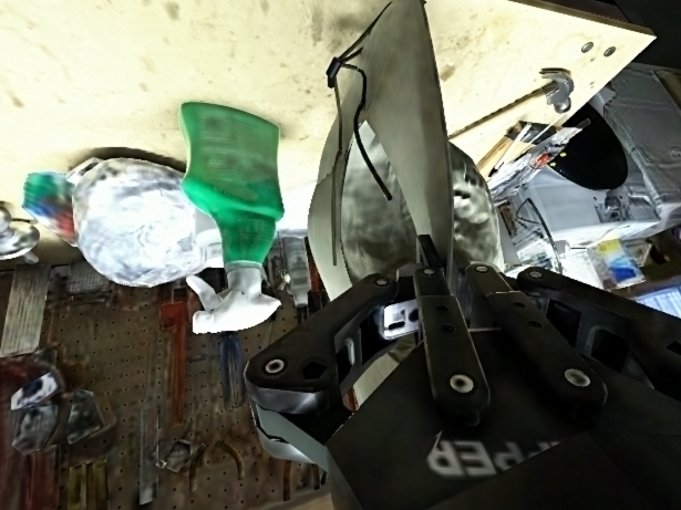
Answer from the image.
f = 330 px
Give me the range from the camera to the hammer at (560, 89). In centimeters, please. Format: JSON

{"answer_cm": 42.7}

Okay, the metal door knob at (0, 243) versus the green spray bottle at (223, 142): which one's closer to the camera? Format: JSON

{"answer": "green spray bottle"}

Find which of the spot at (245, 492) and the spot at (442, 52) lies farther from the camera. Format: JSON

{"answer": "spot at (245, 492)"}

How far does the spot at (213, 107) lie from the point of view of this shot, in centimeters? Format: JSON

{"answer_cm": 40.6}

